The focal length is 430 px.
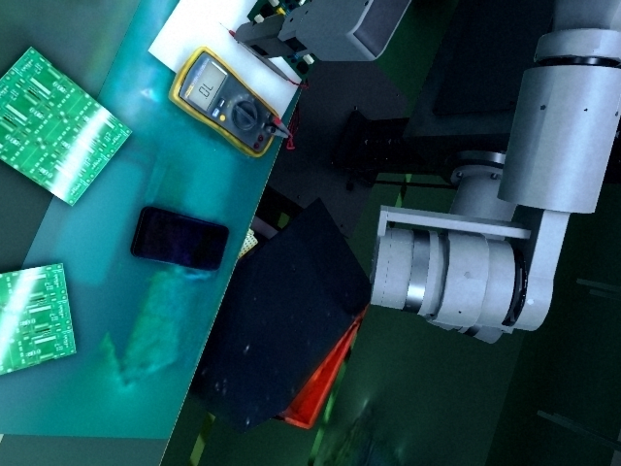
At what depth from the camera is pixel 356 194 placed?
1351 mm

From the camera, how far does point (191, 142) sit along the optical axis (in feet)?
2.126

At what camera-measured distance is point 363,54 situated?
446 millimetres

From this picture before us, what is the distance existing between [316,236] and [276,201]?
0.283 metres

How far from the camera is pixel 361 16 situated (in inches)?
16.35

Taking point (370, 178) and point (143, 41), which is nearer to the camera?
point (143, 41)

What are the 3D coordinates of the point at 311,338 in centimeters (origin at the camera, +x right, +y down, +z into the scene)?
(0.3, 26.8, 108.4)

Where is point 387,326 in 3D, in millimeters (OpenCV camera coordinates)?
(400, 488, 2238)

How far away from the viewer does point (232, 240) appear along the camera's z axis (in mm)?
720

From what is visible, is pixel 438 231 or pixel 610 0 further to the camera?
pixel 438 231

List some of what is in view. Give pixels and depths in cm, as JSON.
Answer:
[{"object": "green circuit board", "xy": [20, 105], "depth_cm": 49.3}, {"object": "black slab", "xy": [179, 239], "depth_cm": 64.4}]

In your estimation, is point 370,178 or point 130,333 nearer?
point 130,333

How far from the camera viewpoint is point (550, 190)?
33.6 centimetres

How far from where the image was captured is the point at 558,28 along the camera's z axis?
0.344 metres

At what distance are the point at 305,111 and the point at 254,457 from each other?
143.9 centimetres

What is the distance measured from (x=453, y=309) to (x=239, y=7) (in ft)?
1.843

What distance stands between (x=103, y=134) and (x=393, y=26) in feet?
1.265

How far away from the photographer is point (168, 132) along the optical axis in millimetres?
623
